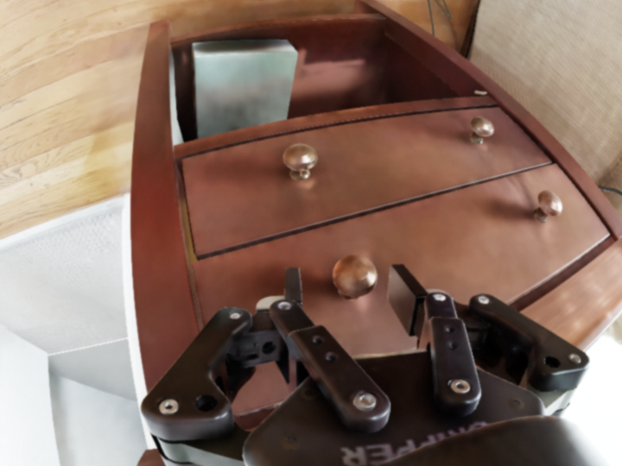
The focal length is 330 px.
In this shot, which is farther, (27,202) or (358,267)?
(27,202)

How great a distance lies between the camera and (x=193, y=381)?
7.8 cm

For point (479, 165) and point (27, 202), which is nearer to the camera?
point (479, 165)

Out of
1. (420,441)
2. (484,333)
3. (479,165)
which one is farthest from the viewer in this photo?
(479,165)

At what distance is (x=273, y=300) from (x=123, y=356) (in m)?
1.992

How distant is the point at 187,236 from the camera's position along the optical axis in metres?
0.230

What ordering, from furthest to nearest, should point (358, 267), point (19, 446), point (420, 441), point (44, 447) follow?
point (44, 447) → point (19, 446) → point (358, 267) → point (420, 441)

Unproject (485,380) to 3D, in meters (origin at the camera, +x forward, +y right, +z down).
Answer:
(0.080, 0.051, 0.043)

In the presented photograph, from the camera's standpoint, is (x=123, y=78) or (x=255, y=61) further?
(x=123, y=78)

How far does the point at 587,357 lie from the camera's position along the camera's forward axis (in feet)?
0.250

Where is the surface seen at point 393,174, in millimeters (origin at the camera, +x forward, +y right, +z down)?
(256, 67, -47)

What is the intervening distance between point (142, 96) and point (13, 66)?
42.6 centimetres

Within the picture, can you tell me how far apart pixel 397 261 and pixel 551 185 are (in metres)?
0.203

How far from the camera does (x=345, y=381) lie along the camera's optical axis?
2.98 inches

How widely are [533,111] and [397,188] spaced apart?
58.6cm

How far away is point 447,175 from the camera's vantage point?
26.0 cm

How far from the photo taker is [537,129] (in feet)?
1.023

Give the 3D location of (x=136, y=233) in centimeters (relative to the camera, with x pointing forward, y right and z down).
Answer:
(20.7, -12.2, 0.0)

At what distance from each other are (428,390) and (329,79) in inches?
23.39

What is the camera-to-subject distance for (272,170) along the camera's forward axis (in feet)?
0.826

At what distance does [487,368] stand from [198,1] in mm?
660

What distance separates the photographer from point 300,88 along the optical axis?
566 mm

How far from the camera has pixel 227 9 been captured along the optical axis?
0.506 meters
